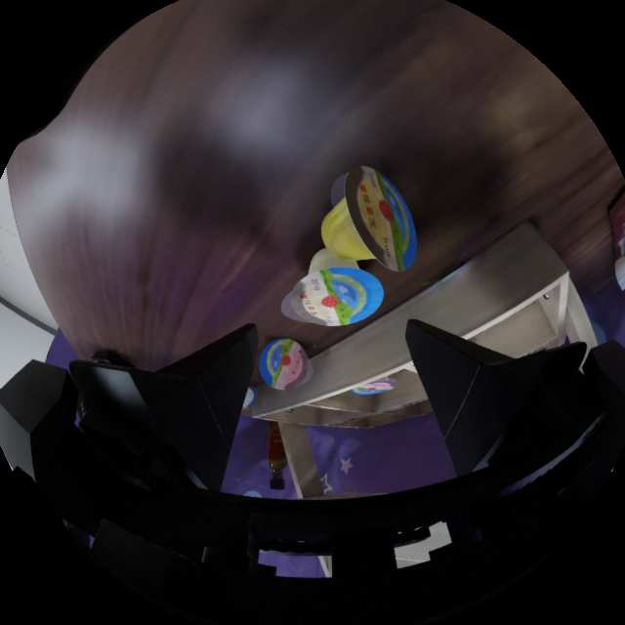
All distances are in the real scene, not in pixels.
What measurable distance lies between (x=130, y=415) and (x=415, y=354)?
0.345 ft

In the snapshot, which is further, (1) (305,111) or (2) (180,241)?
(2) (180,241)

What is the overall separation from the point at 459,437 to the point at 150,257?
0.642 ft

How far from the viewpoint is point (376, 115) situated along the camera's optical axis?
0.072 meters

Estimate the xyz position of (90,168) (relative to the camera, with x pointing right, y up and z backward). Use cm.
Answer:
(-12.6, 8.2, -7.1)

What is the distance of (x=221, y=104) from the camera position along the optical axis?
6.5 centimetres

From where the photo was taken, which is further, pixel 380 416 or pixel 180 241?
pixel 380 416

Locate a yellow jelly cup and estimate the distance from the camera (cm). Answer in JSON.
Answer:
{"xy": [354, 217], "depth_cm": 7.7}

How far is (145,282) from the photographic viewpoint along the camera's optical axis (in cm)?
15.2

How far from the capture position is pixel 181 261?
0.453 ft

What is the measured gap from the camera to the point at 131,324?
0.203m

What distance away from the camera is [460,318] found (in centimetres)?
13.3

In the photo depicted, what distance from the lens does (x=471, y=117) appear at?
2.48 inches

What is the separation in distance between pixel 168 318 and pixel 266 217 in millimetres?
148

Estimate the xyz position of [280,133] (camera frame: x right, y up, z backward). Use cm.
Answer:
(-1.4, 7.7, -8.0)

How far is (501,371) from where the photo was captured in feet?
0.155

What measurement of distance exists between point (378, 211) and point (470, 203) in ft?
0.228
